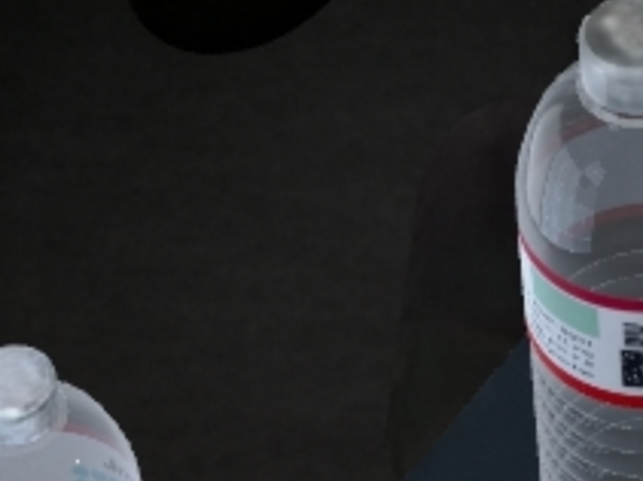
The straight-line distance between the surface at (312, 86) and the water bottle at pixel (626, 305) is 5.2 ft.
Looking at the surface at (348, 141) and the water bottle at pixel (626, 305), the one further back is the surface at (348, 141).
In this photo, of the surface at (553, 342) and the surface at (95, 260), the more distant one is the surface at (95, 260).
